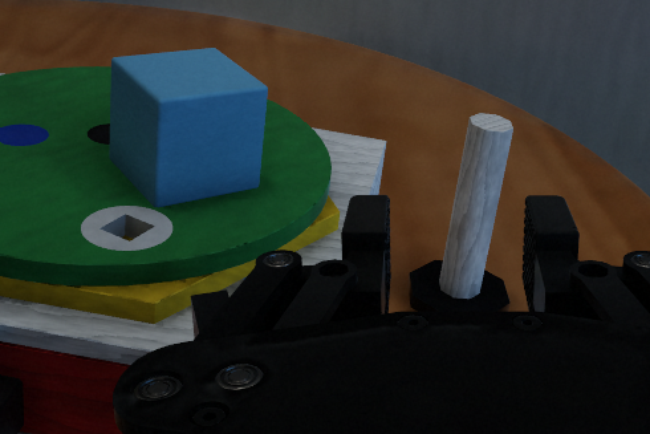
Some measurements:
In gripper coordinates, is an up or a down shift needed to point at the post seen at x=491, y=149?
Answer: down
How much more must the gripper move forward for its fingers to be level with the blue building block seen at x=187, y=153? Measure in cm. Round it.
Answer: 5
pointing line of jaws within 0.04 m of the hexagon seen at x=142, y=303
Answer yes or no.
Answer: no
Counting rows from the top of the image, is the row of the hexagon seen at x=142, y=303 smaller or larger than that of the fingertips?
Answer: larger
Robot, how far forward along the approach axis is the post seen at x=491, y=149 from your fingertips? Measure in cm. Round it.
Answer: 17
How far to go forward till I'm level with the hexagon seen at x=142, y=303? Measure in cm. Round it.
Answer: 2
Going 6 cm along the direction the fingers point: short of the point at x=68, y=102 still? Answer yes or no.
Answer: yes
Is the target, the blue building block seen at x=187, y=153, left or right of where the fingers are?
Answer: left
